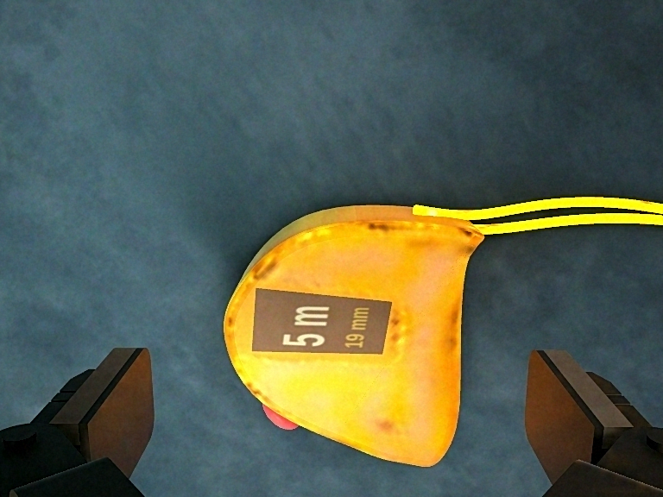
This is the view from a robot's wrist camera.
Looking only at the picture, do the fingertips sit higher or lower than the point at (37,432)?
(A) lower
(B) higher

(B)

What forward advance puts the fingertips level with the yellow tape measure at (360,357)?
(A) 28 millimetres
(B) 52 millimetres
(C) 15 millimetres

(A)

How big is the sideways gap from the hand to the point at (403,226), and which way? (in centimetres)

Right by 1.7 centimetres.

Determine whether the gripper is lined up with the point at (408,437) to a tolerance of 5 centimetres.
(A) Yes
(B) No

(A)

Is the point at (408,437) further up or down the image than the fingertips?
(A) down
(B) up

(A)

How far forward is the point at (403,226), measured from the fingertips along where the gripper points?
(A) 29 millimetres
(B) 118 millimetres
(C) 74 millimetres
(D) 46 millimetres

(A)

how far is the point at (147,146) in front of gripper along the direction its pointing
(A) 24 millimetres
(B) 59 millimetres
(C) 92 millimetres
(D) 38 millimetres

(B)

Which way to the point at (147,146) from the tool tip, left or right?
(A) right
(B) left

(B)

